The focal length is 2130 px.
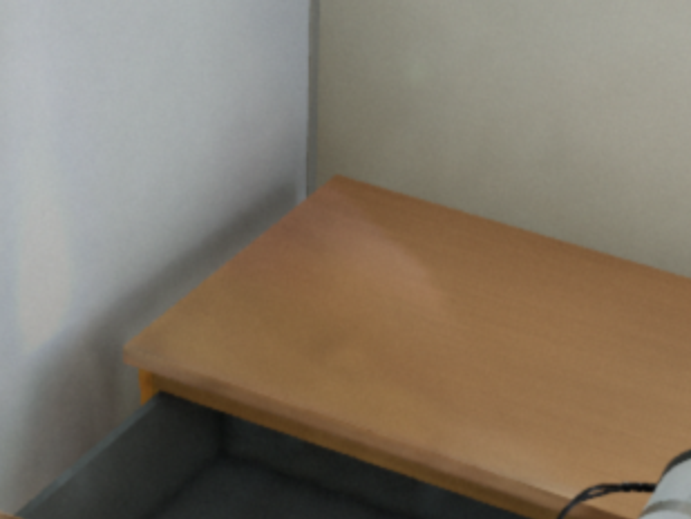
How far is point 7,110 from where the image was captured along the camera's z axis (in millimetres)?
2224

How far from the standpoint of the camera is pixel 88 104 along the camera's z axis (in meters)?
2.35

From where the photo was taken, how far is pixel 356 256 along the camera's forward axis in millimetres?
2565

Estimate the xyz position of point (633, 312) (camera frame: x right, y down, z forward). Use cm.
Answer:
(33.6, 6.1, 247.5)

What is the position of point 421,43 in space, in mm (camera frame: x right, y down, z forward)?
(94, -267, 2647)

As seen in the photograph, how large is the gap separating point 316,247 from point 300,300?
12.6 centimetres

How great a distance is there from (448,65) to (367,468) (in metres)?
0.52

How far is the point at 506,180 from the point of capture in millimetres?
2666

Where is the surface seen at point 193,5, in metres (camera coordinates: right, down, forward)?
(-0.174, -0.291, 2.466)

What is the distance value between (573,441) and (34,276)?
61.7 cm

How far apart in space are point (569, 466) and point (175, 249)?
0.63 metres

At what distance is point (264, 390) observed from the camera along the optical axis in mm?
2310

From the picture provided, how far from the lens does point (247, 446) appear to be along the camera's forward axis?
2.54 metres

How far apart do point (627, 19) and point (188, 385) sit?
2.155 ft

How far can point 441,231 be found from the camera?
262.4cm

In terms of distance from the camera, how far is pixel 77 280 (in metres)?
2.43

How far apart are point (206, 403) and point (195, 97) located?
377mm

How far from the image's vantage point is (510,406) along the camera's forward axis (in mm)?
2298
